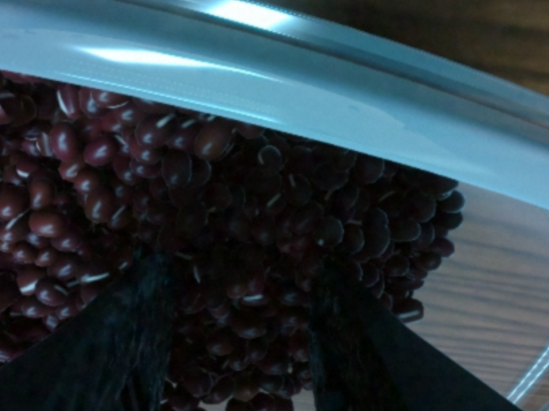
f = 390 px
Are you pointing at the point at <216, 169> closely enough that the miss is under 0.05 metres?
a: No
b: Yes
b
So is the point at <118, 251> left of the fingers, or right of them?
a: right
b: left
b
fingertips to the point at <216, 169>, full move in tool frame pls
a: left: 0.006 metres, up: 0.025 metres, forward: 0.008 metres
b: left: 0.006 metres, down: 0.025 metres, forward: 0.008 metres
a
